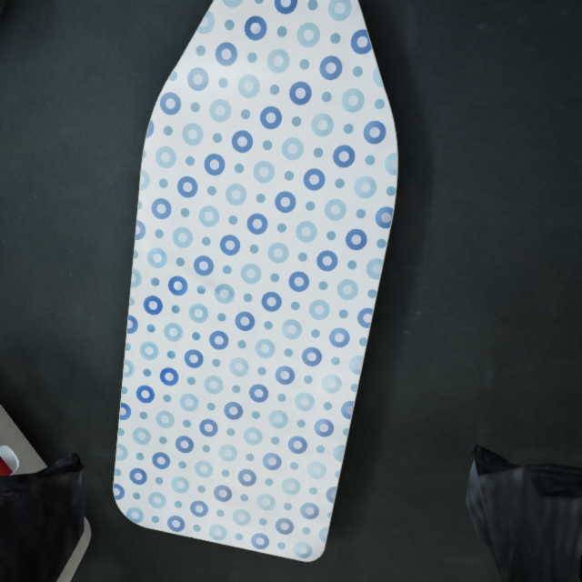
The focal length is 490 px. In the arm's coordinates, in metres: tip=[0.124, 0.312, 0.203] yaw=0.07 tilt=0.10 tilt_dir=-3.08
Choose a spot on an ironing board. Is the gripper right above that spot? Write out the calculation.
Ironing board: pixel (247, 265)
Spot straight below the gripper: (316, 295)
Offset right in the image ≈ -0.031 m
Offset up in the image ≈ 0.013 m
Image right, in the arm's axes = (cos(yaw), sin(yaw)) = (cos(0.07), sin(0.07)) = (0.998, 0.070)
Image up, in the arm's axes = (-sin(yaw), cos(yaw)) = (-0.070, 0.998)
Move = offset right × image right + offset up × image up = -0.031 × (0.998, 0.070) + 0.013 × (-0.070, 0.998) = (-0.032, 0.011) m
New position = tip + move = (0.124, 0.312) + (-0.032, 0.011) = (0.092, 0.323) m
Distance to move = √((-0.032)² + 0.011²) = 0.034 m
Lined up (within 0.02 m)? 0.034 ≥ 0.02, so no
